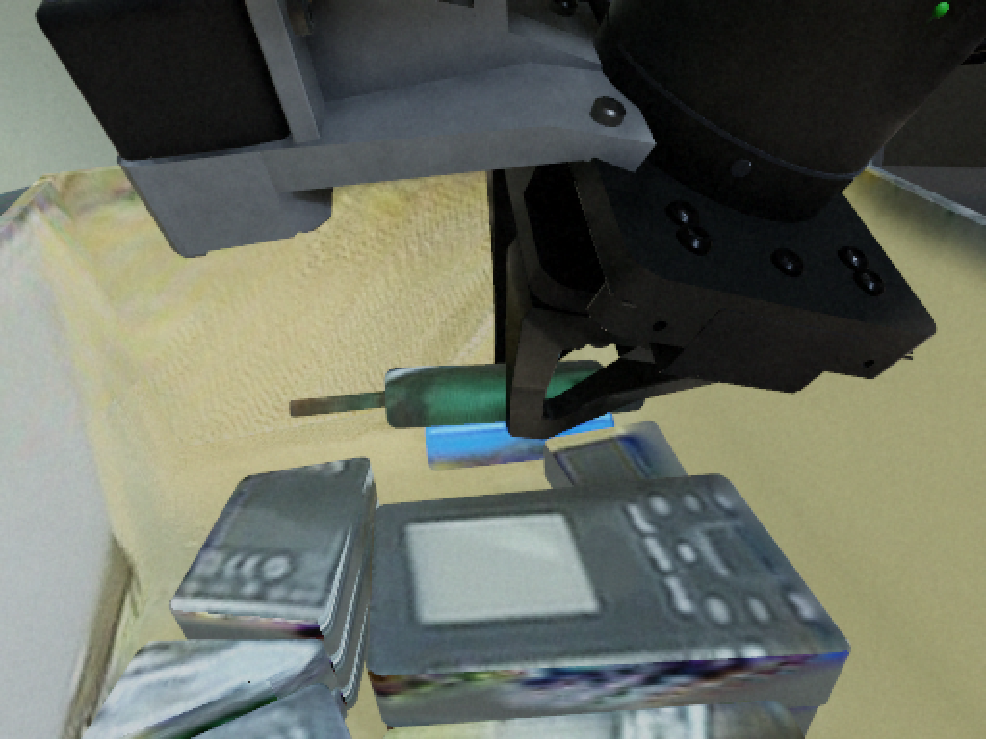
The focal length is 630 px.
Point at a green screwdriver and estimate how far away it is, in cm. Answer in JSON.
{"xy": [441, 401], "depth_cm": 18.4}
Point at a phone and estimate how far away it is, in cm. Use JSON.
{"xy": [178, 680], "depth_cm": 12.8}
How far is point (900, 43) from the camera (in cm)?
8.9
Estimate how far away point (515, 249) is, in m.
0.127
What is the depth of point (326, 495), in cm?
16.1
